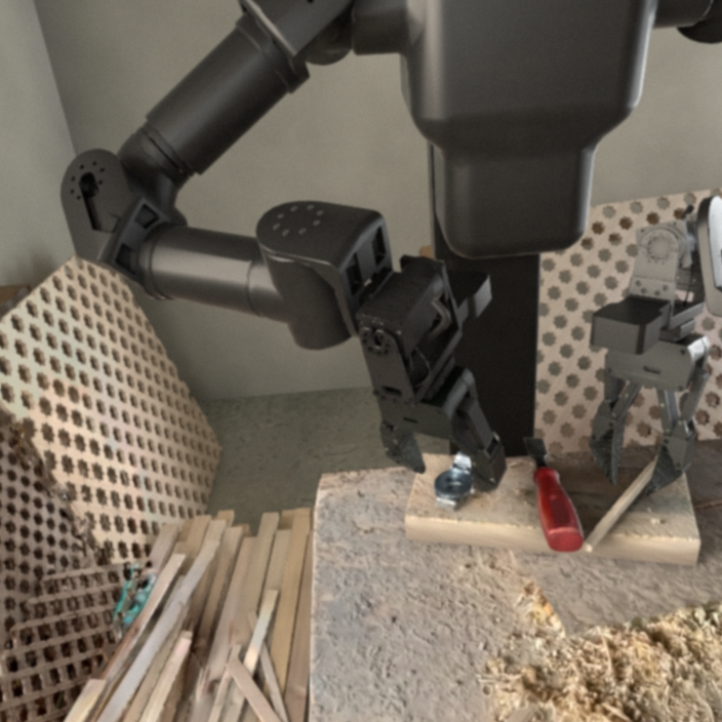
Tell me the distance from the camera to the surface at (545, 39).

I'd estimate 27.6 inches.

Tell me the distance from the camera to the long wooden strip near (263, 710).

I'd estimate 50.8 inches.

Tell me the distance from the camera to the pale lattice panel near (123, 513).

I'd estimate 70.3 inches.

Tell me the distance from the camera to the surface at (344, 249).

I'd estimate 21.2 inches.

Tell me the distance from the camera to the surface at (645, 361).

I'd estimate 25.7 inches.

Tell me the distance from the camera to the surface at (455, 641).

I'd estimate 24.3 inches.

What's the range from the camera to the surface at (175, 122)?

The camera is 28.1 inches from the surface at (175, 122).

